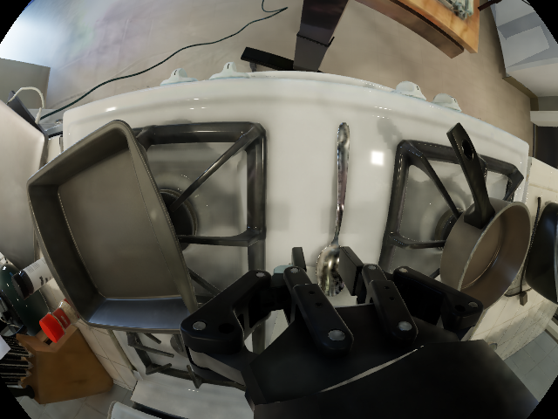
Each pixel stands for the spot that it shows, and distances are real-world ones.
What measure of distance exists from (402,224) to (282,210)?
0.562 ft

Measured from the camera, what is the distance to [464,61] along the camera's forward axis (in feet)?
2.908

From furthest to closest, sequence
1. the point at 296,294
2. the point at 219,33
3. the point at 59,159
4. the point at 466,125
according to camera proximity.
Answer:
the point at 219,33 > the point at 466,125 > the point at 59,159 > the point at 296,294

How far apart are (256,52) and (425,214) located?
1000 mm

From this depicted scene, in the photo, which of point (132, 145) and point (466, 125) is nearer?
point (132, 145)

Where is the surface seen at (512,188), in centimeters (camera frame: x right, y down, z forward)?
(34.7, -3.0, 20.1)

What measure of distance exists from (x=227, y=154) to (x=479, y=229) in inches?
10.52

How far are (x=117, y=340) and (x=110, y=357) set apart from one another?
0.084 meters

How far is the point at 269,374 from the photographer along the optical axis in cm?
5.3

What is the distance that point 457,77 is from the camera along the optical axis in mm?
927

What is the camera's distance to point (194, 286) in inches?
12.06

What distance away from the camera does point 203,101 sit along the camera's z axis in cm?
20.4

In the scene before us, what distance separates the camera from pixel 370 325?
7.4cm

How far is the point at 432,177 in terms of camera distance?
20.0 cm

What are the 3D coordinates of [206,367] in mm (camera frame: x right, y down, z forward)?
(-28, 61, 68)

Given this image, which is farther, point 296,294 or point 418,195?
point 418,195

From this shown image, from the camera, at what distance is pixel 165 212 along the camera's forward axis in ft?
0.530
